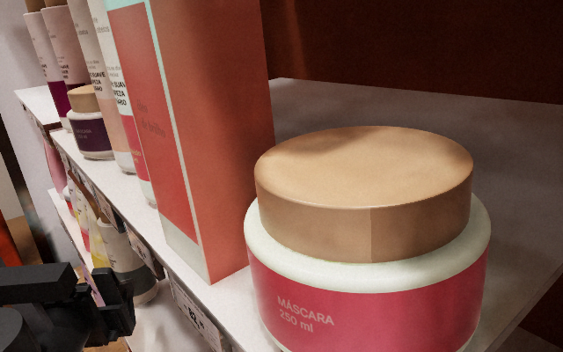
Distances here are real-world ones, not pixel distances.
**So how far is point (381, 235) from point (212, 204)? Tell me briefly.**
90 millimeters or so.

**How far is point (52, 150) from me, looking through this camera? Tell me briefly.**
Approximately 954 millimeters.

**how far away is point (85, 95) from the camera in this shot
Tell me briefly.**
363 millimeters from the camera.

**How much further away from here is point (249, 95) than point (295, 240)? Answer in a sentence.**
My estimate is 53 millimeters.

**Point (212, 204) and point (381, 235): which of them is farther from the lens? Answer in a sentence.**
Point (212, 204) lies farther out.

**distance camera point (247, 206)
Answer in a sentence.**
It's 187 millimeters away.

